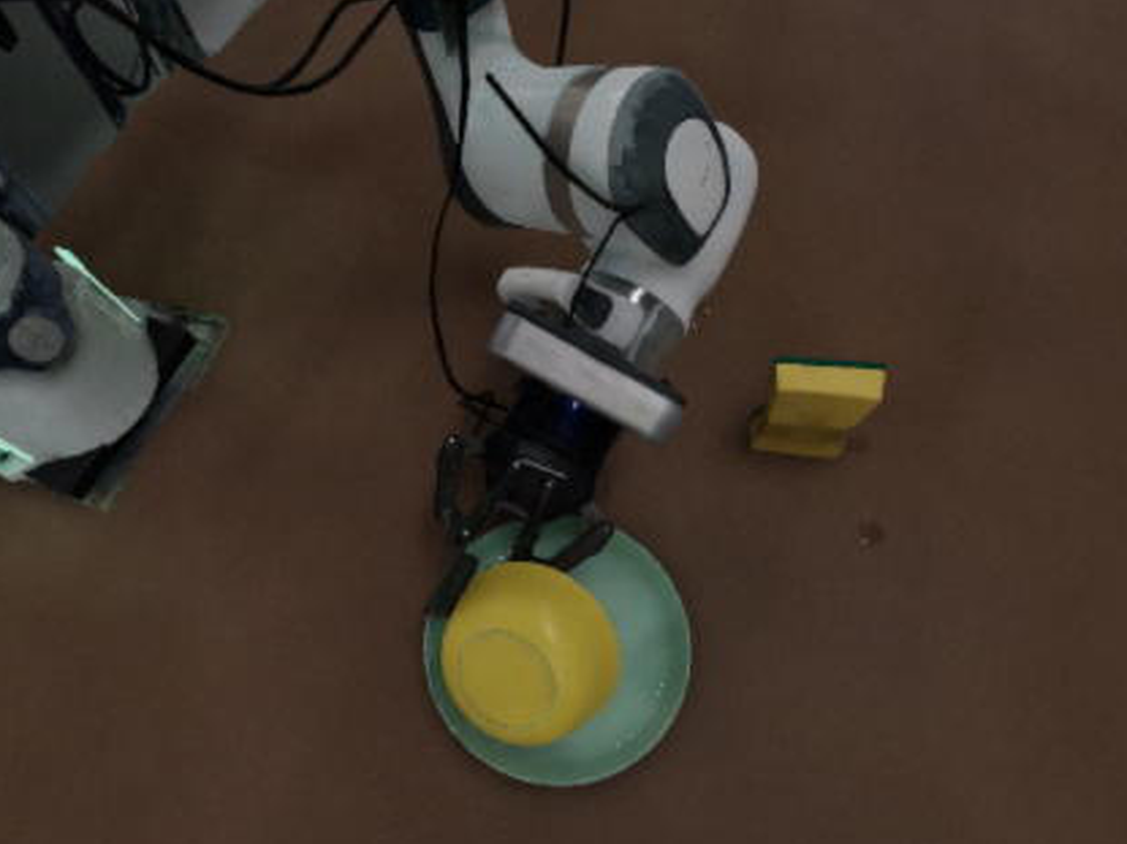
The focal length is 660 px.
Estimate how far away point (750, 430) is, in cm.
53.4
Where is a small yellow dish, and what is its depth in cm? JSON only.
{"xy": [514, 663], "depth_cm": 39.2}
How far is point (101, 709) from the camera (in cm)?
48.2
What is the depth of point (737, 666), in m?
0.467
